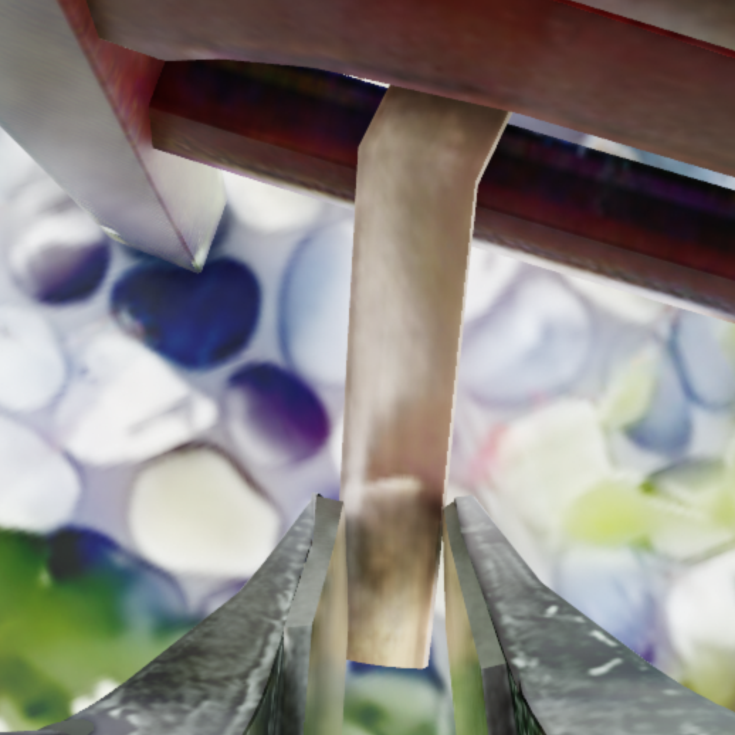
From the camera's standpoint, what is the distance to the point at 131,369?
329mm

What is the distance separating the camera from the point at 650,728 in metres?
0.07

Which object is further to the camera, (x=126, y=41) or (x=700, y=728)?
(x=126, y=41)

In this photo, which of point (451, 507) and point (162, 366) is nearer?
point (451, 507)

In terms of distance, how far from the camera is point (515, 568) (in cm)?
11.0

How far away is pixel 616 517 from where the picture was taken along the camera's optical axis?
13.00 inches

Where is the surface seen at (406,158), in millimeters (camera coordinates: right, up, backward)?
(6, 31, -146)

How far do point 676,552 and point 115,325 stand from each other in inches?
7.98

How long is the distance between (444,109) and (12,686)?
26.9cm

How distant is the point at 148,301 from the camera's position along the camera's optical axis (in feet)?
1.08

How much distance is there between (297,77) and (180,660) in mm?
123

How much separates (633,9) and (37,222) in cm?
27.5

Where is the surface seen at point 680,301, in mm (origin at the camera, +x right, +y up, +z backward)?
(63, 13, -199)

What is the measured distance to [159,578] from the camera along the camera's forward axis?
0.33m

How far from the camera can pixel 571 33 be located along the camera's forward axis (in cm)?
9.8

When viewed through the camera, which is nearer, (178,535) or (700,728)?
(700,728)

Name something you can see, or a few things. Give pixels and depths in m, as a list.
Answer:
- bent firewood strip [413, 254]: 0.146 m

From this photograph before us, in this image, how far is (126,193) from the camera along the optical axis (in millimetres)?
235
